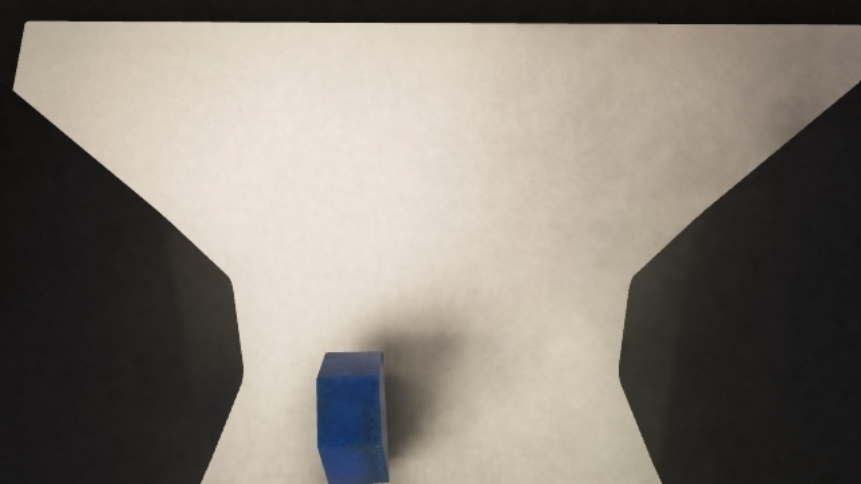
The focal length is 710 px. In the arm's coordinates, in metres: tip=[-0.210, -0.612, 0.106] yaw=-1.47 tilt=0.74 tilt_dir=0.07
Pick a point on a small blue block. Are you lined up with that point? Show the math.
Small blue block: pixel (357, 425)
Going straight down, the gripper lands at: (422, 387)
Gap right in the picture ≈ -0.010 m
Gap up in the picture ≈ -0.008 m
Picture right, in the arm's axes = (cos(yaw), sin(yaw)) = (cos(-1.47), sin(-1.47)) = (0.101, -0.995)
Picture up, in the arm's axes = (-sin(yaw), cos(yaw)) = (0.995, 0.101)
Move = gap right · picture right + gap up · picture up = -0.010 · (0.101, -0.995) + (-0.008) · (0.995, 0.101) = (-0.009, 0.009) m
Goal = tip + move = (-0.210, -0.612) + (-0.009, 0.009) = (-0.219, -0.603) m
Distance to move = √((-0.009)² + 0.009²) = 0.013 m
Lined up (within 0.02 m)? 0.013 < 0.02, so yes
